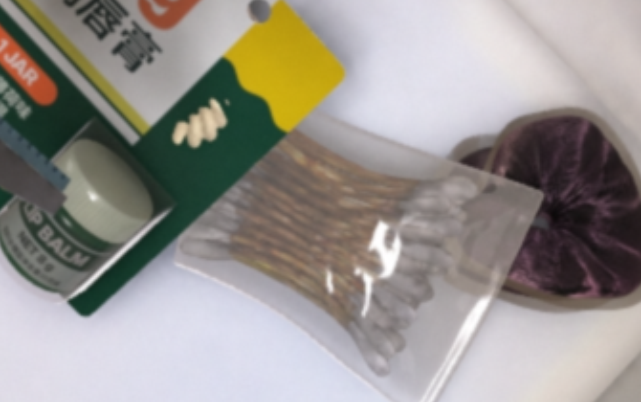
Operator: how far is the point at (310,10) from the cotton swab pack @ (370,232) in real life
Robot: I get 8.1 cm.
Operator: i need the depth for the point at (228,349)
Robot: About 42.1 cm from the camera.
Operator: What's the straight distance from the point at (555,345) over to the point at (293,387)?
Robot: Looks like 8.2 cm.
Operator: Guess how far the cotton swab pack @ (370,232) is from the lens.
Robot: 38.4 cm from the camera.
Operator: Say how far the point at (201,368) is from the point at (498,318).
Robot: Around 9.2 cm.
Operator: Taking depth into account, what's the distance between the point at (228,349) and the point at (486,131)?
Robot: I get 10.4 cm.
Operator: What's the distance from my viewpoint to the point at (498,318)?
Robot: Roughly 43.3 cm.
